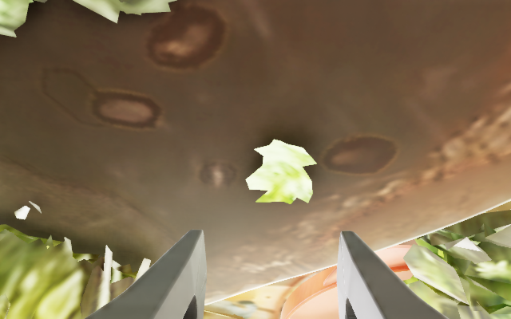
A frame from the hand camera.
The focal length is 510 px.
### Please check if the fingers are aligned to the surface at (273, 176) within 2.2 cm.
Yes.

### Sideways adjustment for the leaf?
Right 0.5 cm.

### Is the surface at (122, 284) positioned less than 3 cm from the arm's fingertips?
No.

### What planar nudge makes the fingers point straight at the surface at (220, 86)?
Left 1.1 cm; up 3.8 cm.

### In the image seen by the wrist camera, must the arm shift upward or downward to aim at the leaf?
Up.

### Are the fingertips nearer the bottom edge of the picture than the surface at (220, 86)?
Yes.

